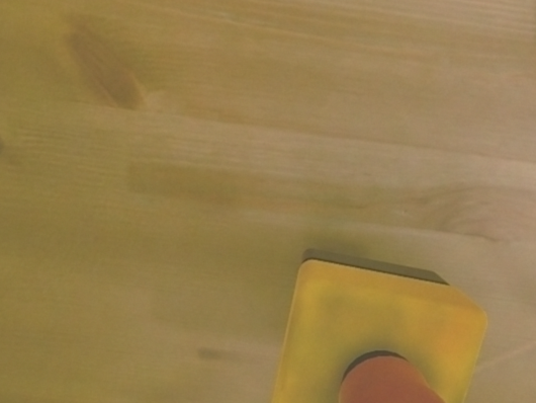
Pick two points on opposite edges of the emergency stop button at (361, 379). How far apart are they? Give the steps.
Physical span ≈ 7.3 cm
Opposite edges: (279, 363), (464, 400)
Span in pixels = √((464 − 279)² + (400 − 363)²) = 189 px
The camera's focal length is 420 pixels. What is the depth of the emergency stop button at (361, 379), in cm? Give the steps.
Depth = focal length × physical span ÷ span in pixels = 420 × 7.3 ÷ 189 = 16.2 cm
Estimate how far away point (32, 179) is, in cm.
24.7
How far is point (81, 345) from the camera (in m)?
0.267
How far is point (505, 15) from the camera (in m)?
0.233
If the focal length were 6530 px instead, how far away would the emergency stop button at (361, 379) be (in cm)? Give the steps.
Depth = focal length × physical span ÷ span in pixels = 6530 × 7.3 ÷ 189 = 252.2 cm
